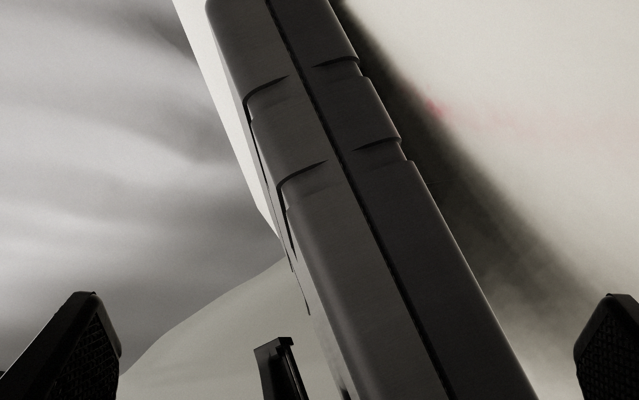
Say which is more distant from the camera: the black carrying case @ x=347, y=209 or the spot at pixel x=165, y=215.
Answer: the spot at pixel x=165, y=215
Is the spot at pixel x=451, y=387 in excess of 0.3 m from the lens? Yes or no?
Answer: no
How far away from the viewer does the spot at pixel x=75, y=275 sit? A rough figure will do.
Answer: 1.38 m
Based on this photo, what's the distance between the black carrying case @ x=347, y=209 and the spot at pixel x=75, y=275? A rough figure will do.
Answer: 1.39 m
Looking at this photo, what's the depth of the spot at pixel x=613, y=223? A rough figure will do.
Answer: 0.15 m
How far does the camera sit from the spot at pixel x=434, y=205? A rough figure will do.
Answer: 0.18 m
